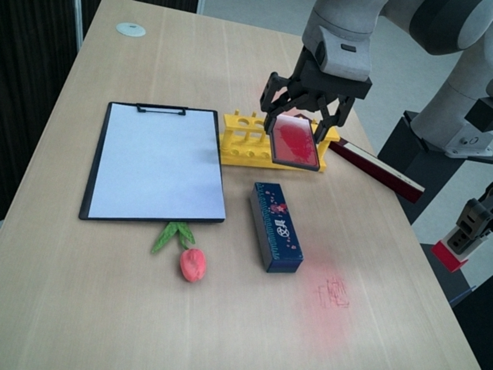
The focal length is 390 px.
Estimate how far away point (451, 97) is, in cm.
93.6
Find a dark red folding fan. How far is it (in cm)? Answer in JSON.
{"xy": [408, 187], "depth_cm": 81.3}
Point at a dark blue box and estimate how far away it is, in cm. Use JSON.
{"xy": [277, 242], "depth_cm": 60.0}
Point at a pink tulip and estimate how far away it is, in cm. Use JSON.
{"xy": [197, 266], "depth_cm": 54.5}
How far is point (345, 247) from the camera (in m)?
0.68
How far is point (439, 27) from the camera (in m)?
0.47
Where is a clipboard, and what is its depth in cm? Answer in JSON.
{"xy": [130, 182], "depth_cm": 65.5}
